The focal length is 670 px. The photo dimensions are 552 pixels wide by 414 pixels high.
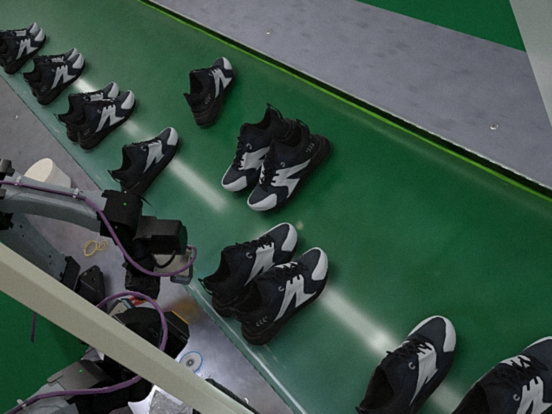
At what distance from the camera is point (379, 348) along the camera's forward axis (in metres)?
1.133

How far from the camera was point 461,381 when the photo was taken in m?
1.030

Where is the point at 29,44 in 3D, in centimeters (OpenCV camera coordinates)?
(-96.2, -63.2, 260.9)

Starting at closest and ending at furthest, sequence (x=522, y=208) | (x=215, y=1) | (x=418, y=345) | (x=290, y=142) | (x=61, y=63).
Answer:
1. (x=418, y=345)
2. (x=522, y=208)
3. (x=290, y=142)
4. (x=215, y=1)
5. (x=61, y=63)

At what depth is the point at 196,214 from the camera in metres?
1.578

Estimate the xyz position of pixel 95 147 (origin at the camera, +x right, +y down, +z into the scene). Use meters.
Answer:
(-0.536, -0.176, 1.991)

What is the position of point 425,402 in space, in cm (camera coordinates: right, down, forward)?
(23.2, 30.3, 104.0)

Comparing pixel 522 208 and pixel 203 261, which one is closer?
pixel 522 208

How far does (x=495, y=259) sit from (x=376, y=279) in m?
0.214

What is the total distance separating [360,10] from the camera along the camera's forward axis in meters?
1.669

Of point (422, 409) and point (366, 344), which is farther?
point (366, 344)

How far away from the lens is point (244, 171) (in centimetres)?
150.3

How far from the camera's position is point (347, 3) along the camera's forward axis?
5.627ft

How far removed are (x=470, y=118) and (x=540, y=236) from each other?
29.3cm

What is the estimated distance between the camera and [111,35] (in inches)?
93.82

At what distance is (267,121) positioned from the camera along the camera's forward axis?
60.66 inches

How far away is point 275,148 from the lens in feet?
4.589

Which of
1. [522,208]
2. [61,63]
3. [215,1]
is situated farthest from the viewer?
[61,63]

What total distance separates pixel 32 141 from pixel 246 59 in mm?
799

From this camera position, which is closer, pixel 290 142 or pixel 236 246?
pixel 236 246

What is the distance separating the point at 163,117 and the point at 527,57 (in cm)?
100.3

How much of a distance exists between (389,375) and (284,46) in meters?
1.029

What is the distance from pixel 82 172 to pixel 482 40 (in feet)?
3.709
